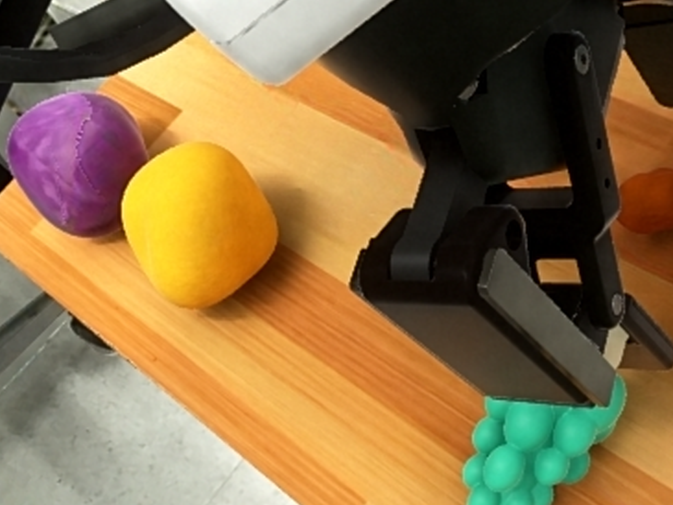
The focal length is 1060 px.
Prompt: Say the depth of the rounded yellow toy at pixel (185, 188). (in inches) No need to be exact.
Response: The depth is 16 in.

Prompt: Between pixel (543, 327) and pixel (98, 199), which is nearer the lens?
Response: Pixel (543, 327) is nearer the lens.

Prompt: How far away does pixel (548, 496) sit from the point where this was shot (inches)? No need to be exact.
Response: Approximately 13 in.

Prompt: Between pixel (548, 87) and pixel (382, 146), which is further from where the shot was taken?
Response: I'd go with pixel (382, 146).

